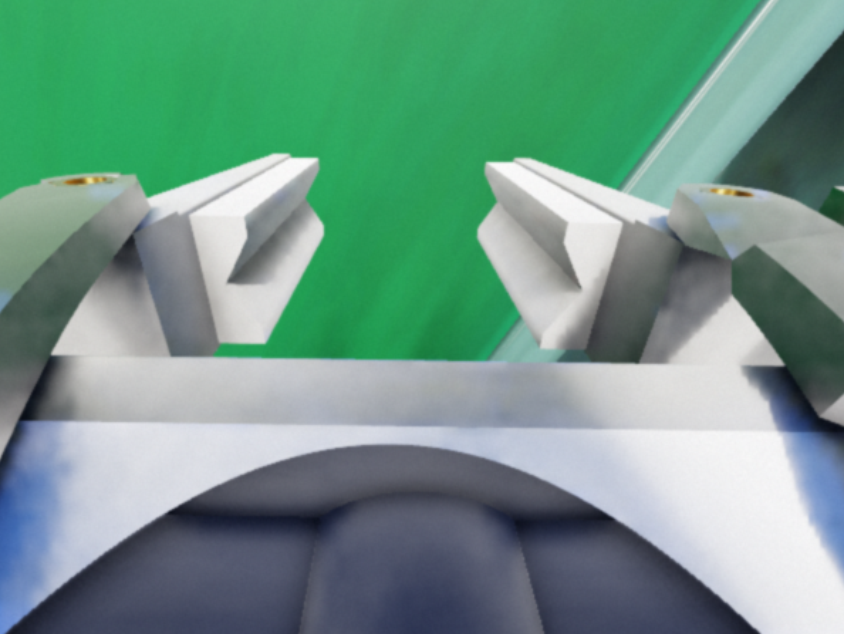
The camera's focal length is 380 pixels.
Input: In a straight line, how far is the spot at 375,142 from the fingertips, in cm? Number only.
Output: 9.7
Input: In a straight line, how far is the spot at 615,2 from the fingertips, in cm? Number only.
Output: 14.7
